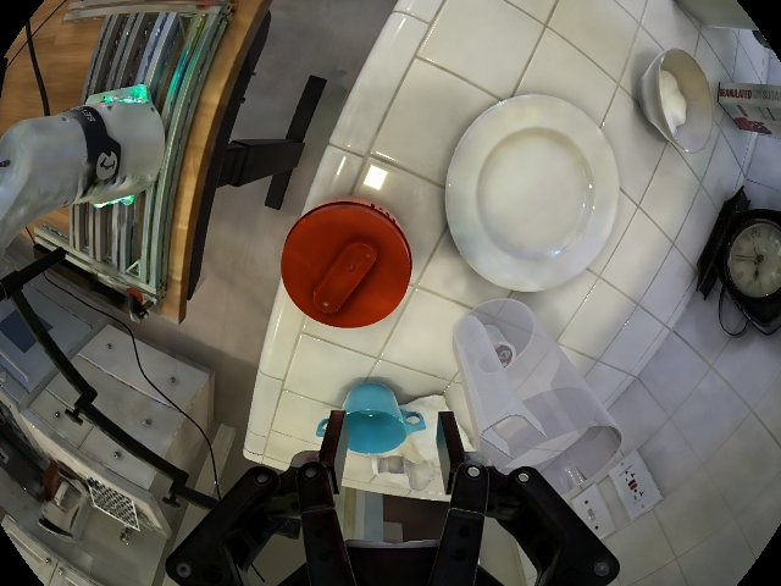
Lining my fingers up with the teal blue cup located at <366, 432> takes a sideways move of 3.5 cm left.
The lateral offset of the clear plastic container located at <576, 437> from the gripper fingertips is 19.4 cm right.
The left-right offset of pixel <469, 15> with respect to the end effector is 7.7 cm right.
The off-center distance of the white plate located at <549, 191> from the gripper centerline is 17.0 cm right.
The alignment correction needed for pixel <378, 128> in the gripper's frame is 1.2 cm left and 18.1 cm up.
As shown by the wrist cam, the gripper reaches the clear plastic container located at <576, 437> in aim by moving down.
